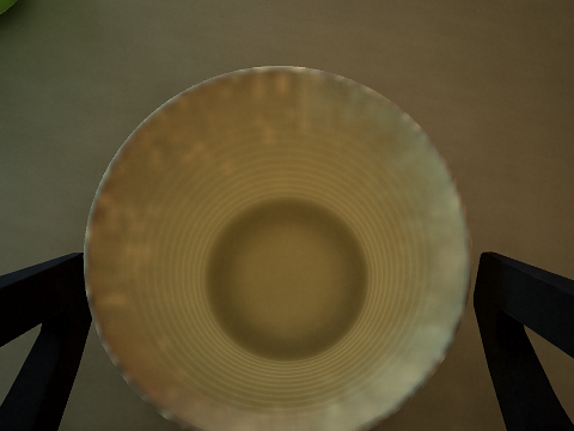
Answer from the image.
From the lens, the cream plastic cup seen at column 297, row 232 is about 0.195 meters away.
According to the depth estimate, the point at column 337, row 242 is 0.193 meters from the camera.
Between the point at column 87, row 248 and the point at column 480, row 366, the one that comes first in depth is the point at column 87, row 248.
